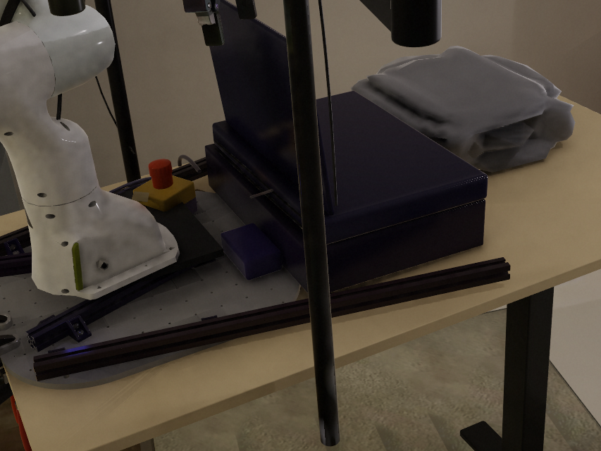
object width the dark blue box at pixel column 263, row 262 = 0.07 meters
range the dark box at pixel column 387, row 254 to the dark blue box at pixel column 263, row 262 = 0.19 meters
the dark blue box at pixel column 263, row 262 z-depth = 1.41 meters
